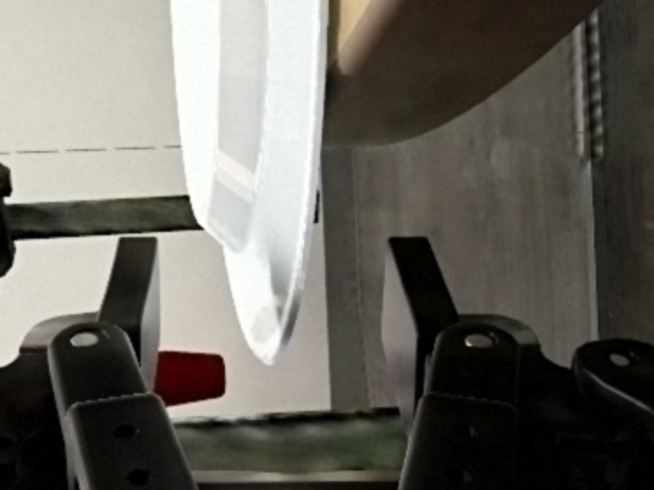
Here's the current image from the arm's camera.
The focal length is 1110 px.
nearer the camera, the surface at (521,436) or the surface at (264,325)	the surface at (521,436)
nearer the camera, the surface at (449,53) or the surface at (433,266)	the surface at (449,53)
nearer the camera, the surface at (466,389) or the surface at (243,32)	the surface at (466,389)
